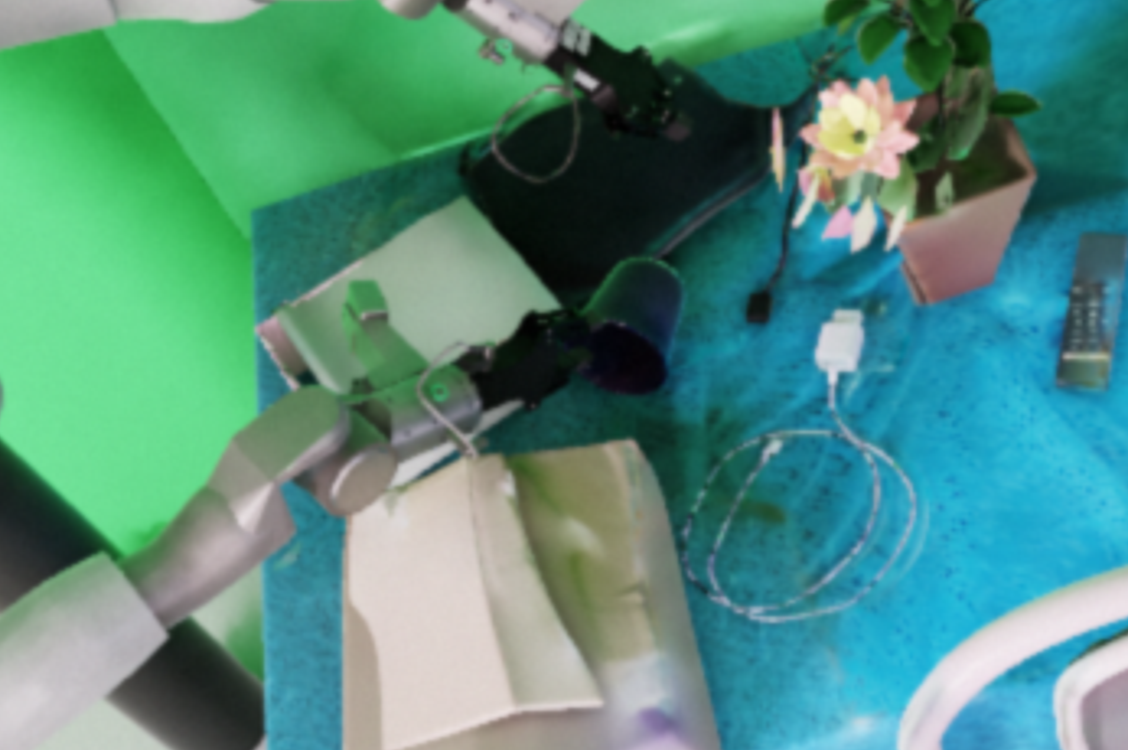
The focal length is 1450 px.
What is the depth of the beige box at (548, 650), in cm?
112.5
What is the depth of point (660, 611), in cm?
111.1
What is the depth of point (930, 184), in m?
1.221
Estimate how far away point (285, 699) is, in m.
1.243
